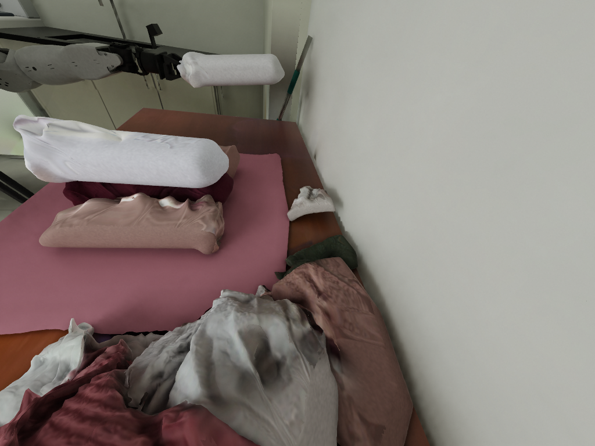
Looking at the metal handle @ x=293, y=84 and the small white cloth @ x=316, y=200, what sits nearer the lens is the small white cloth.
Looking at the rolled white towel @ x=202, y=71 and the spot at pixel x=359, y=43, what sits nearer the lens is the spot at pixel x=359, y=43.
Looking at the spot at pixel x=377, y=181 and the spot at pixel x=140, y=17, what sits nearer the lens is the spot at pixel x=377, y=181.
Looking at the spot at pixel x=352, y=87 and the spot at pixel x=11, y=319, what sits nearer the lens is the spot at pixel x=11, y=319.
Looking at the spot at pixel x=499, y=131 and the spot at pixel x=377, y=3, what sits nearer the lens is the spot at pixel x=499, y=131.
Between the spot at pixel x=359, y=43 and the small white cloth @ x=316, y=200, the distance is 396 mm.
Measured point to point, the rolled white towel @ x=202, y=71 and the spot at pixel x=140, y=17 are 1951 mm apart.
